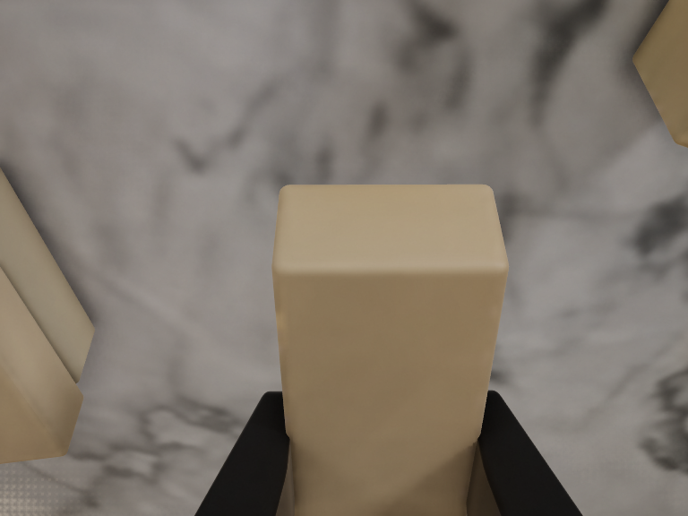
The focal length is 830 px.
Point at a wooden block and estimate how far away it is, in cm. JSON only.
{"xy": [402, 279], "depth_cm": 8.7}
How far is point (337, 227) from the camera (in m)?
0.090
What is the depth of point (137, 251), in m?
0.160
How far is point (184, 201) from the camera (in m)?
0.151
